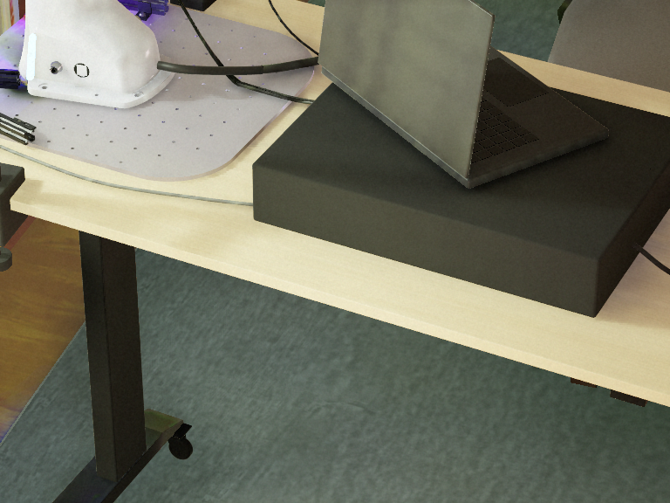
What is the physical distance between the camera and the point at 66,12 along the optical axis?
3214mm

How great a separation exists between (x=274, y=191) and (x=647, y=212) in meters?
0.479

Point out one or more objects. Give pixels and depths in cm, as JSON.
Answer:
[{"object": "laptop", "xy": [422, 92], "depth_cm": 293.5}]

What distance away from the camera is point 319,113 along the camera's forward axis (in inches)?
120.77

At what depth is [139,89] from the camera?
10.676 ft

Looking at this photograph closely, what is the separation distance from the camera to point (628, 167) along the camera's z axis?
2.961 meters

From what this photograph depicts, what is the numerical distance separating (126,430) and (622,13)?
1262 millimetres

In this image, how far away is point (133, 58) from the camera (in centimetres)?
323.4

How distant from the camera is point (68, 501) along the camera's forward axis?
3.873 metres

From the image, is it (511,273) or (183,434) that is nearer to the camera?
(511,273)

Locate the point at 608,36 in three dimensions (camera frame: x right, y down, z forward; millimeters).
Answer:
(509, -400, 4286)

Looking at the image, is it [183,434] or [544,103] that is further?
[183,434]

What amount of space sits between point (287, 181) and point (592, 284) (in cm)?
42.1

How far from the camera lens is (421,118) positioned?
2.949 m

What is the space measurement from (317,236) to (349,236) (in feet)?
0.155

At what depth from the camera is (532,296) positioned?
286.7cm

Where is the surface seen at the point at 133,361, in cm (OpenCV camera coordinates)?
(-33.7, 18.4, 384.6)

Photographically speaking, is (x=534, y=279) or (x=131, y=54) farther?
(x=131, y=54)
